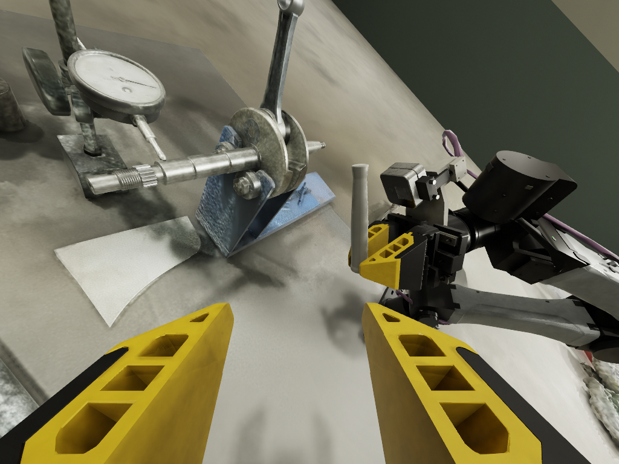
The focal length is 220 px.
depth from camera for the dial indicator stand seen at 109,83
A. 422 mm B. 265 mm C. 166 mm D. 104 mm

C.

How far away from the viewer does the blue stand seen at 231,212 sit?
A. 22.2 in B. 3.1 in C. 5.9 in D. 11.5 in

D.

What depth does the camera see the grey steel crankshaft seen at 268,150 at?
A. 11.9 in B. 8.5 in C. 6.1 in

B.

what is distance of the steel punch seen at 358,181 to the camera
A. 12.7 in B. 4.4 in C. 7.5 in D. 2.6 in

C.

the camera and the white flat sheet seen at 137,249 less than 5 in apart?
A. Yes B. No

B.

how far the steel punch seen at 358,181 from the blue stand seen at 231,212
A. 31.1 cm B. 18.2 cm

B.

